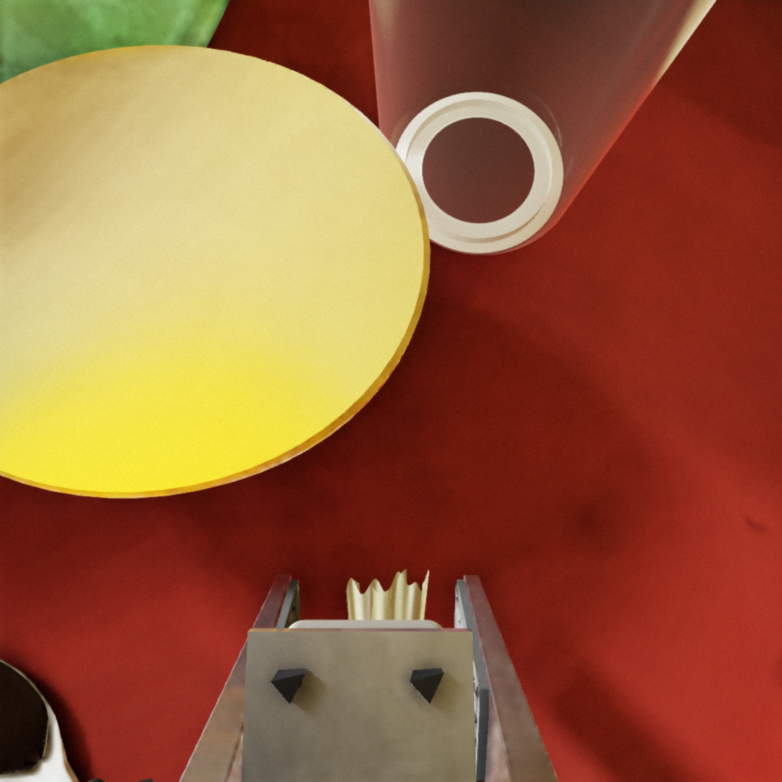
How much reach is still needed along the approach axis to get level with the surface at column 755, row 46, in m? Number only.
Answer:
0.094
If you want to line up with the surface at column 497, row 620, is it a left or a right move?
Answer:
right
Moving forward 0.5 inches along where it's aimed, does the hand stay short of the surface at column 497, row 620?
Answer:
yes
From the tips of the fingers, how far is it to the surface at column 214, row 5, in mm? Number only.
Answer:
221
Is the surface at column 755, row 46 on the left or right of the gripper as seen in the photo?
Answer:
right
